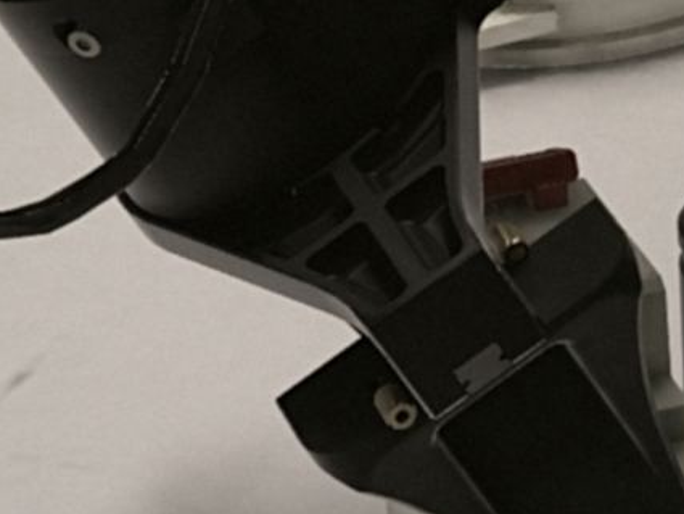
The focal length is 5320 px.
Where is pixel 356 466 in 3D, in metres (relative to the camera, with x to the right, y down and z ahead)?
(0.002, 0.030, 0.764)

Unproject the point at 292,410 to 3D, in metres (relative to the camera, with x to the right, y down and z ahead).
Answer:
(-0.007, 0.022, 0.776)

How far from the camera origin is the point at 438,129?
0.778m

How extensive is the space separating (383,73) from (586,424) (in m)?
0.061

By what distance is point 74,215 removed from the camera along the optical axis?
0.755m

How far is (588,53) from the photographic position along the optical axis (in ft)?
3.367

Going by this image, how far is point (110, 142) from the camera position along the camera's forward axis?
78.4cm

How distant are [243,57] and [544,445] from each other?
0.249 ft

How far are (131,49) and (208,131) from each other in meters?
0.018

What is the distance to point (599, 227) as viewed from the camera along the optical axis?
0.772 metres

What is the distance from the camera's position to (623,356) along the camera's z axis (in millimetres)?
775

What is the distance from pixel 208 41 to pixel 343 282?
0.134ft

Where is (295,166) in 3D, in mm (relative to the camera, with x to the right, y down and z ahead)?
(-7, -13, 777)

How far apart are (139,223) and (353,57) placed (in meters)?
0.047

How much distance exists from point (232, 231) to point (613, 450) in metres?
0.067

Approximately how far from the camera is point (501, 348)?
748 mm

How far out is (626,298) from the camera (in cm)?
76.5

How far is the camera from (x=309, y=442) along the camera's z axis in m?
0.767
